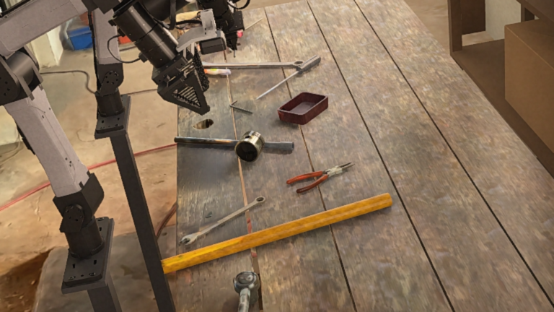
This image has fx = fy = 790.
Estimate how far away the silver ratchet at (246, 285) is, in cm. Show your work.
Real size ≈ 5.5 cm
Endpoints: (244, 271), (250, 304)
Size in the image = √((250 − 244)² + (304 − 271)²) = 34 px
Depth = focal length × real size / size in the image = 790 × 5.5 / 34 = 127.8 cm
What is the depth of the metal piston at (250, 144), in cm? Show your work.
Real size ≈ 7.1 cm
Endpoints: (240, 160), (258, 133)
Size in the image = √((258 − 240)² + (160 − 133)²) = 32 px
Depth = focal length × real size / size in the image = 790 × 7.1 / 32 = 175.3 cm
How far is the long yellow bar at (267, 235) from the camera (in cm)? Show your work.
Real size ≈ 43.9 cm
Endpoints: (162, 267), (390, 198)
Size in the image = √((390 − 162)² + (267 − 198)²) = 238 px
Depth = focal length × real size / size in the image = 790 × 43.9 / 238 = 145.7 cm
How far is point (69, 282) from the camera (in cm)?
141.4
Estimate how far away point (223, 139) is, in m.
1.798
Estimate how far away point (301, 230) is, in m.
1.442
